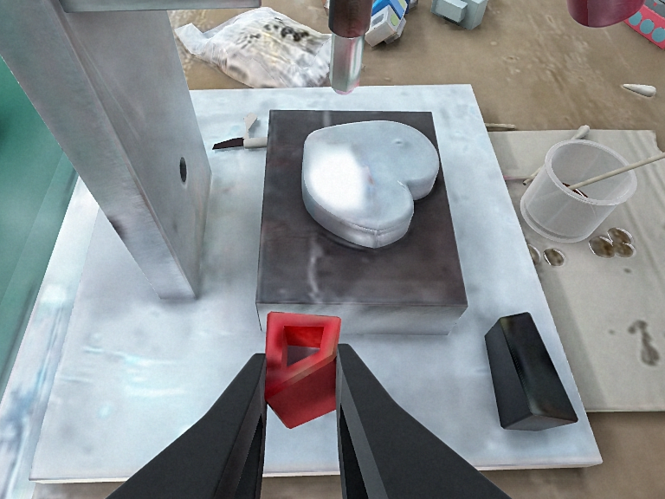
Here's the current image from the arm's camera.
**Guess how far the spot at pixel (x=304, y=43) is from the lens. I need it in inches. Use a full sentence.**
The estimated depth of the spot at pixel (x=304, y=43) from the camera is 11.2 in.

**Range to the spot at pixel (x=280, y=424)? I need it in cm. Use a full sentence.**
Seen from the camera, the spot at pixel (x=280, y=424) lies at a depth of 16.2 cm.

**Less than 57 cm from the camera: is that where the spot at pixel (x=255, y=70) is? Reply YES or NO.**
YES

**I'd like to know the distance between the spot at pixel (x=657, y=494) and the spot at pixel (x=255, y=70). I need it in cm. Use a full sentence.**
Taking depth into account, the spot at pixel (x=657, y=494) and the spot at pixel (x=255, y=70) are 28.1 cm apart.

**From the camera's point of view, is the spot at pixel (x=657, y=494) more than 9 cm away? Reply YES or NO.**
YES

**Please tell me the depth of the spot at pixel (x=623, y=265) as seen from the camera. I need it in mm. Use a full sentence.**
The spot at pixel (x=623, y=265) lies at roughly 222 mm from the camera.

